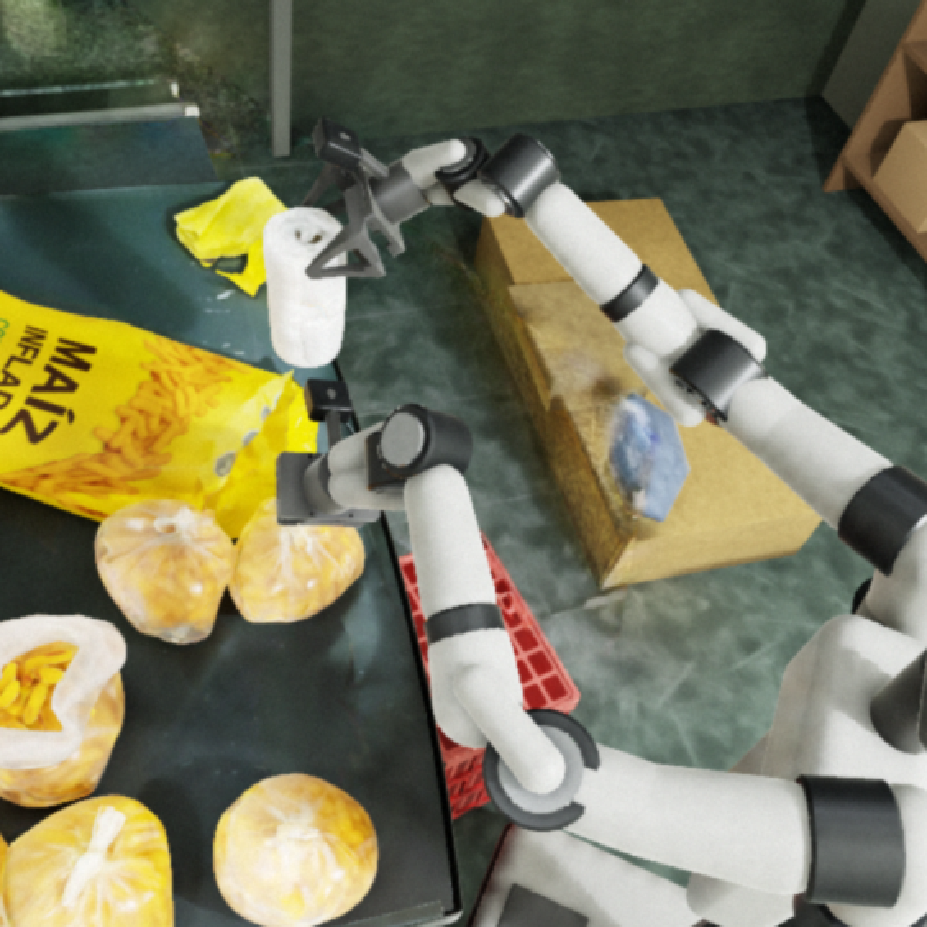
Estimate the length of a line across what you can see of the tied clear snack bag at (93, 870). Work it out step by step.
Physical size ≈ 14.2 cm
Endpoints: (4, 870), (170, 870)
Size in the image = 170 - 4 = 166 px
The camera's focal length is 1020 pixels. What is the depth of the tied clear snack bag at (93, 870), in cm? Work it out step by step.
Distance from the camera = focal length * physical size / size in the image = 1020 * 14.2 / 166 = 87.3 cm
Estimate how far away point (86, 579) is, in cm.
118.1
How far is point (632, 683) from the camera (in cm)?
236.6
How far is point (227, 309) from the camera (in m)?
1.460
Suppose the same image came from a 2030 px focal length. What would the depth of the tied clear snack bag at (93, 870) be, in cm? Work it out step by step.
Distance from the camera = focal length * physical size / size in the image = 2030 * 14.2 / 166 = 173.7 cm
